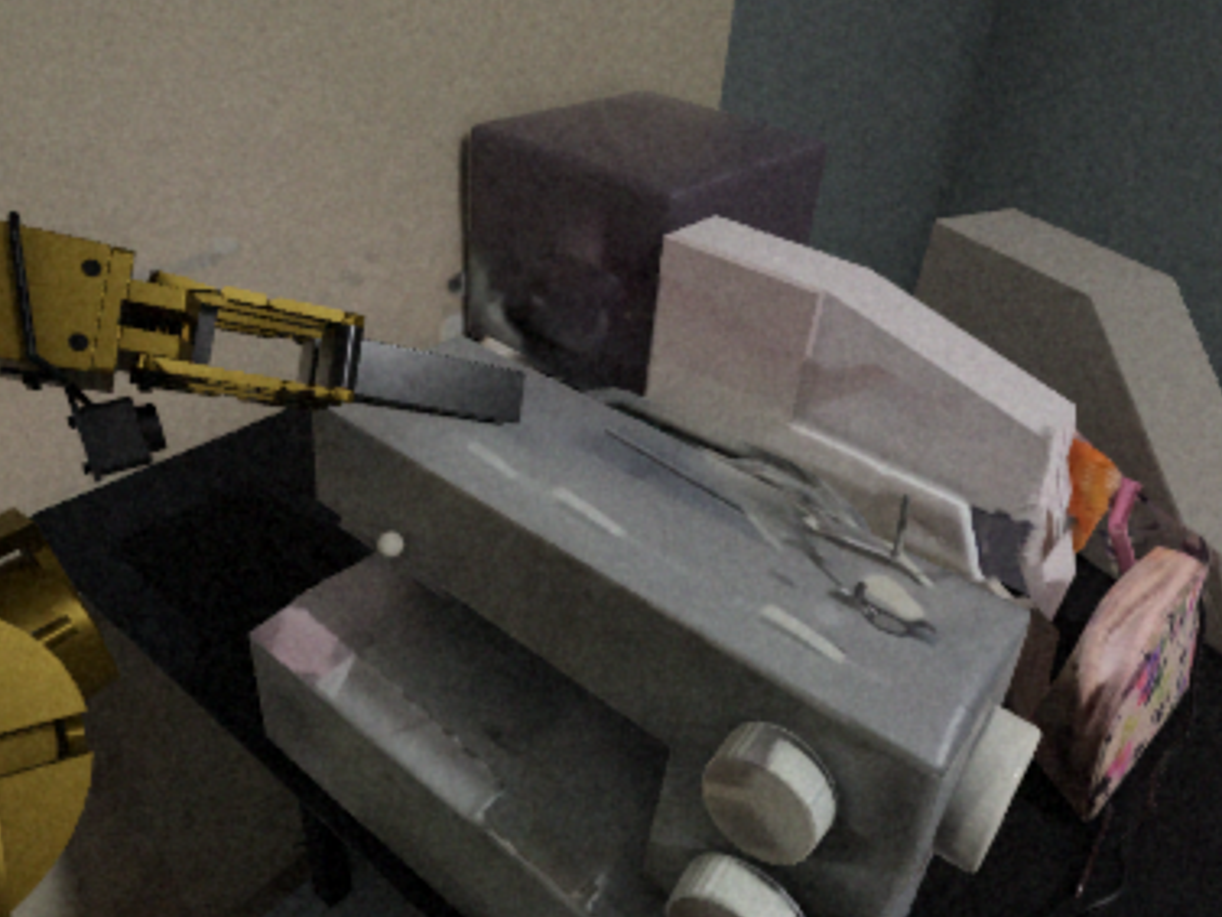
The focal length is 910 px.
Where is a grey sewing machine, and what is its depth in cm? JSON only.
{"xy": [742, 704], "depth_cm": 39.8}
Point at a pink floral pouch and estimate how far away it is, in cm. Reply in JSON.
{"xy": [1077, 717], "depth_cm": 62.7}
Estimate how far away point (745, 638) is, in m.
0.40
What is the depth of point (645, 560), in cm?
43.6
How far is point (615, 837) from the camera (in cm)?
50.9
